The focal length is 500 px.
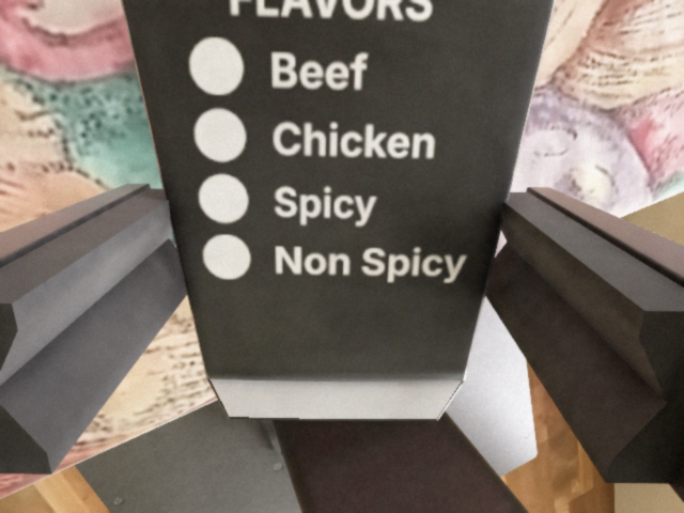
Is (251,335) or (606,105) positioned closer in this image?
(251,335)

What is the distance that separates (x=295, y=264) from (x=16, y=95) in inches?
3.21

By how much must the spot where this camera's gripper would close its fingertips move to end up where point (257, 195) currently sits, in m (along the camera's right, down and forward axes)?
(-0.015, -0.006, -0.019)

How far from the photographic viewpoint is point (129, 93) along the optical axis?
125 millimetres

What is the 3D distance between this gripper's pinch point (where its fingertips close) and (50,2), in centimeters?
8.4

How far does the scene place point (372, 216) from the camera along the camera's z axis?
0.092 meters

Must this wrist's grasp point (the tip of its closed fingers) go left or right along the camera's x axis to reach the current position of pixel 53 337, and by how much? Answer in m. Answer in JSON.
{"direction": "left", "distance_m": 0.036}

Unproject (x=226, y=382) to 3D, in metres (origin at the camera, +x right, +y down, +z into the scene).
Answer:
(-0.024, 0.026, 0.104)

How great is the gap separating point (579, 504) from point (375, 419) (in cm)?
197.1

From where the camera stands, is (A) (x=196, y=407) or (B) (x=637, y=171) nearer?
(A) (x=196, y=407)

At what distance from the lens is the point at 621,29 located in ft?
0.558

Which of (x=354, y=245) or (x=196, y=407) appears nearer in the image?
(x=354, y=245)

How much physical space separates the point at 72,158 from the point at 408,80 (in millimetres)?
91

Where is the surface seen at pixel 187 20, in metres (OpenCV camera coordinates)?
(-0.025, -0.039, 0.081)

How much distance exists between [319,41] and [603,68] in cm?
13.6

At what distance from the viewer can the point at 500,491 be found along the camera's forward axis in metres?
0.336

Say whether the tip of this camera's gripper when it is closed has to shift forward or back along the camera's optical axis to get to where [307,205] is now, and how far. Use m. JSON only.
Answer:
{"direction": "back", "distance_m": 0.019}

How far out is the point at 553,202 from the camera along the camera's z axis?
0.290 feet

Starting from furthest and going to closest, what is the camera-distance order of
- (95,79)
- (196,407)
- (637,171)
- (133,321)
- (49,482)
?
(49,482)
(637,171)
(196,407)
(95,79)
(133,321)

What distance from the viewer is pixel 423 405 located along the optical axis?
0.104 meters

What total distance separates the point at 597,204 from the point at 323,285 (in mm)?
149

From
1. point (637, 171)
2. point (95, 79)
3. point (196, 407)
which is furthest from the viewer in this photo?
point (637, 171)

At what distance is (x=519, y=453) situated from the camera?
0.796 metres

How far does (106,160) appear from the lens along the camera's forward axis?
129mm

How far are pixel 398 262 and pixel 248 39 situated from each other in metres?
0.047

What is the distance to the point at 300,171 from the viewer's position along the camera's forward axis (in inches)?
3.52

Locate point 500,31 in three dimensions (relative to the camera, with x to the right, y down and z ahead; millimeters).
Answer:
(26, -37, 82)
